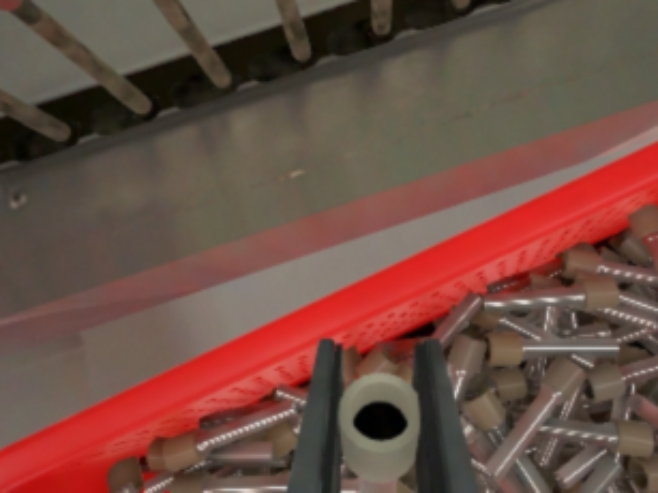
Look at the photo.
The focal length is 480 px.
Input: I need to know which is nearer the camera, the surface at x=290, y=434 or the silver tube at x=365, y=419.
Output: In this photo, of the surface at x=290, y=434 and the silver tube at x=365, y=419, the one closer to the camera is the silver tube at x=365, y=419.
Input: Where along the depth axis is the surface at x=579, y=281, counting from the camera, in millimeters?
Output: The camera sees the surface at x=579, y=281 at a depth of 309 millimeters.
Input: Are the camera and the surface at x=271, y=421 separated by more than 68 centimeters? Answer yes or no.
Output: No.
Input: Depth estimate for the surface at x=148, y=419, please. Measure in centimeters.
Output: From the lens, the surface at x=148, y=419 is about 25.9 centimeters away.
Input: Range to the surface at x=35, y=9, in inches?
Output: The depth of the surface at x=35, y=9 is 8.1 inches.
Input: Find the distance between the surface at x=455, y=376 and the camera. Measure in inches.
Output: The range from the camera to the surface at x=455, y=376 is 12.2 inches.
